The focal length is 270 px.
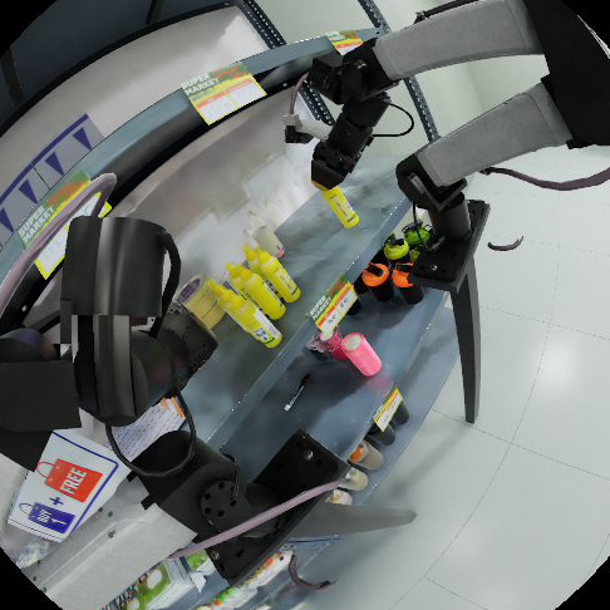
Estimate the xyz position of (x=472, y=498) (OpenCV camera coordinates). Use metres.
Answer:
(0.609, 0.713, 0.678)

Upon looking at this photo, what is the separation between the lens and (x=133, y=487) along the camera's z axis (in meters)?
0.145

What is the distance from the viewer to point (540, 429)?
683 millimetres

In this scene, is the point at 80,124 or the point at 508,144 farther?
the point at 80,124

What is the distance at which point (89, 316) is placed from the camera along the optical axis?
122 millimetres

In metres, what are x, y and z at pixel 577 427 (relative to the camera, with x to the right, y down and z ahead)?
(1.040, 0.473, 0.577)

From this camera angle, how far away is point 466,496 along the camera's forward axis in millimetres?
699

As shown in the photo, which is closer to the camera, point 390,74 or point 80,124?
point 390,74

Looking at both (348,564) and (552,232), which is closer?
(348,564)

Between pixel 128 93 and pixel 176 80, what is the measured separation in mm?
136

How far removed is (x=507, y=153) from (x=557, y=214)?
190.3cm

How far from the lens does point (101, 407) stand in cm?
11.6

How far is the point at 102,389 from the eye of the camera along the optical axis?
117mm

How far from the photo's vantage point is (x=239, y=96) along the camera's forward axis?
0.892 ft

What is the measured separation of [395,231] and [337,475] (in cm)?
126.0

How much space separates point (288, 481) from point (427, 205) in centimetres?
37.8

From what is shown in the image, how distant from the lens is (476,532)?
578 mm
